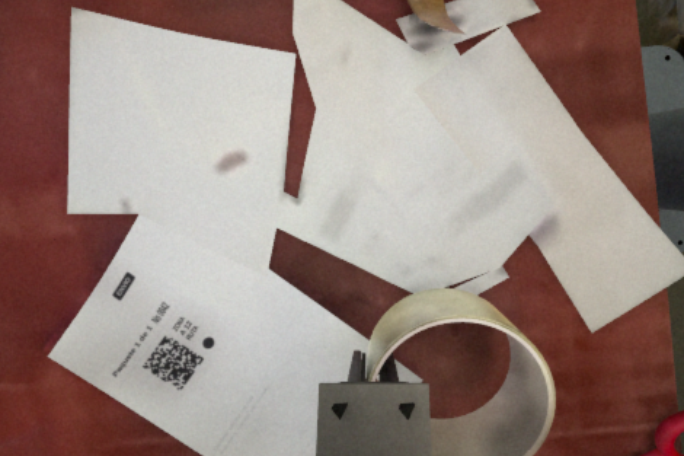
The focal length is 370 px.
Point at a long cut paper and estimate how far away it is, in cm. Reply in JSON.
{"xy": [581, 235], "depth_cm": 23.2}
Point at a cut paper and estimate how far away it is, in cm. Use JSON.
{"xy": [374, 159], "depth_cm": 22.8}
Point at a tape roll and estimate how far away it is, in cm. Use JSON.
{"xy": [508, 437], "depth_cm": 18.8}
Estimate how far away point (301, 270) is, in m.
0.237
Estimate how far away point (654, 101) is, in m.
0.847
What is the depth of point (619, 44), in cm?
22.3
